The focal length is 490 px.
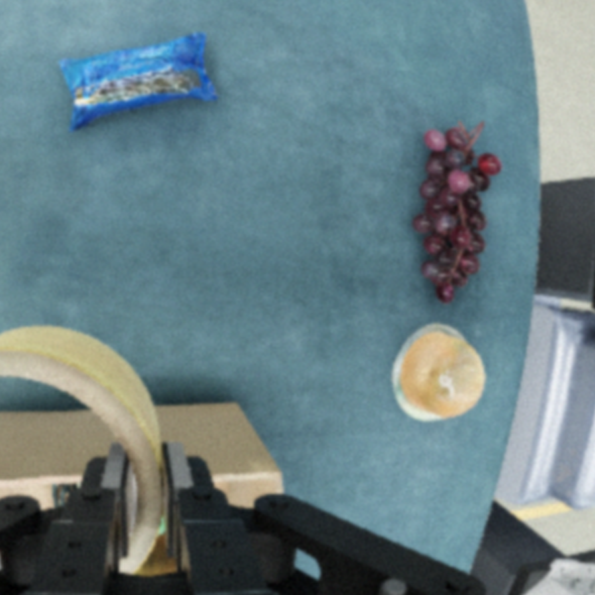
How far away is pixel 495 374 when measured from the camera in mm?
484

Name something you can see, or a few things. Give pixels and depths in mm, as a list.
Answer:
- red grapes [438, 190]: 419 mm
- blue snack packet [130, 69]: 322 mm
- orange jelly cup [430, 386]: 407 mm

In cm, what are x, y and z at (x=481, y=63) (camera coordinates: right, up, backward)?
(20.4, 24.4, -45.8)

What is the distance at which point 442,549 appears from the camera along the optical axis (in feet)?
1.604

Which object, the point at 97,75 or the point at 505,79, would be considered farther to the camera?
the point at 505,79

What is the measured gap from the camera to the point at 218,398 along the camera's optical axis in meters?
0.396

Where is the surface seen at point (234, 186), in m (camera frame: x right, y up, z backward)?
(-0.048, 0.090, -0.389)

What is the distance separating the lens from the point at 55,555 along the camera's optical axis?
0.067 meters

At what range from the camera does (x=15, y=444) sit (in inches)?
10.27

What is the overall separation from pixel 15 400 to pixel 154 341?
0.420 feet

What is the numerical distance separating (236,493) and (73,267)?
8.75 inches

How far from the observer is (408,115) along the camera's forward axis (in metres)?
0.433

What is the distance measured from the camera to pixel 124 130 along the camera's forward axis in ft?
1.176

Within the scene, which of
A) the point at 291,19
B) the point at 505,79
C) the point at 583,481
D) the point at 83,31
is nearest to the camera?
the point at 83,31

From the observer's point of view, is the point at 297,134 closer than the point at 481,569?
Yes

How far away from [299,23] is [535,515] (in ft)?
5.806

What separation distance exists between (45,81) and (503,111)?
1.430 feet

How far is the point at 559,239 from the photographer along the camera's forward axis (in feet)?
1.897
